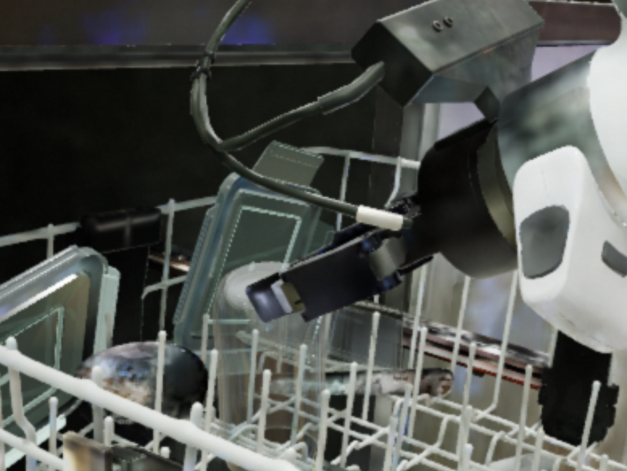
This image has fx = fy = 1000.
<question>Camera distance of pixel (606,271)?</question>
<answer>roughly 42.9 cm</answer>
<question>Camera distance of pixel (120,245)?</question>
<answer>roughly 68.6 cm</answer>
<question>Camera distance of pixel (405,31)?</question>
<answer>roughly 42.9 cm</answer>
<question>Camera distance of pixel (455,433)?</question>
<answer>roughly 106.2 cm</answer>
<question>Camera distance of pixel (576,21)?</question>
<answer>roughly 105.7 cm</answer>
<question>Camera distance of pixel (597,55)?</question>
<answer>roughly 44.2 cm</answer>
